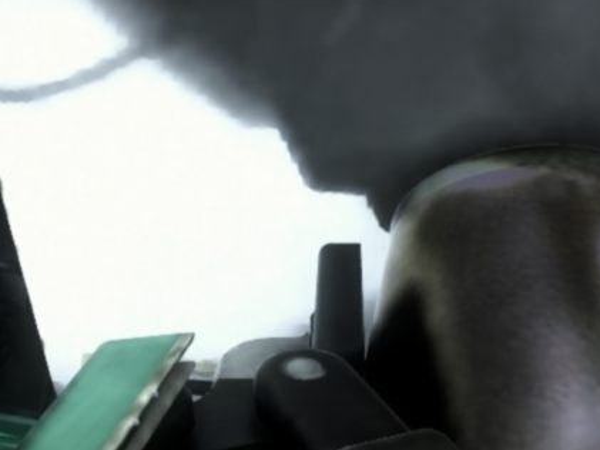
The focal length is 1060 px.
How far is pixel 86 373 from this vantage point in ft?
0.375

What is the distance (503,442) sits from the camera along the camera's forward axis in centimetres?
12.9

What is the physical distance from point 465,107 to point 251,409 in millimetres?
60

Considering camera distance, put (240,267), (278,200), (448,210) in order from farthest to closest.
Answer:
(240,267), (278,200), (448,210)

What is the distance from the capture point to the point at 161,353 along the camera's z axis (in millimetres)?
118

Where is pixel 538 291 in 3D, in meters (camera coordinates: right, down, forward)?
(0.032, 0.009, 0.142)

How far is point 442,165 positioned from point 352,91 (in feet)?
0.081

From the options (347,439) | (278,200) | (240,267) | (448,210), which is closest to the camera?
(347,439)

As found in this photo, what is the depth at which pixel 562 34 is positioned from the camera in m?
0.144

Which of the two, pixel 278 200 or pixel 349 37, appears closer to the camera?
pixel 349 37

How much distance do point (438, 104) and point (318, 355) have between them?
51 millimetres

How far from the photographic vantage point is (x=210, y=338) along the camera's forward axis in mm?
227

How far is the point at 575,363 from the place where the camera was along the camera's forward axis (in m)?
0.134

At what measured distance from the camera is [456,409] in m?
0.135

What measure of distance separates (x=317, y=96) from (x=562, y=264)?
0.141 ft

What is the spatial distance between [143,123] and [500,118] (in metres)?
0.054

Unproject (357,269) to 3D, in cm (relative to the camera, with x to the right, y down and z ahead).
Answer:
(0.8, 0.6, 15.2)

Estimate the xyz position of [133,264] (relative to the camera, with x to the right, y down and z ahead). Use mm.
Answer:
(-31, 7, 199)

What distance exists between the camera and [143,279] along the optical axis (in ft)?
0.672

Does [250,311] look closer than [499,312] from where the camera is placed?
No

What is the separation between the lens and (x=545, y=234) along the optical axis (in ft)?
0.487

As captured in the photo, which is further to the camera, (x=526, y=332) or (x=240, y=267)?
(x=240, y=267)

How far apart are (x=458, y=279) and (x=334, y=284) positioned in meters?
0.018
